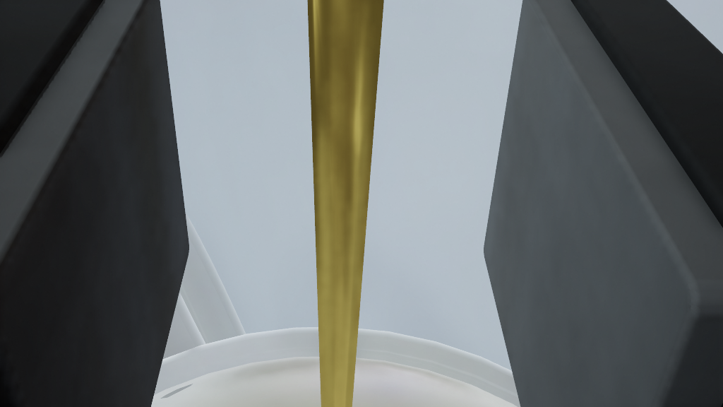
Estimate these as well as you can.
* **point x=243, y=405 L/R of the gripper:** left
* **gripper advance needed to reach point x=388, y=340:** 0.6 cm
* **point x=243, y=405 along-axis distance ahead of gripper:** 3.5 cm
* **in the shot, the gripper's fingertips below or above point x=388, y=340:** above
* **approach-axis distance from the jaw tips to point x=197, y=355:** 0.6 cm
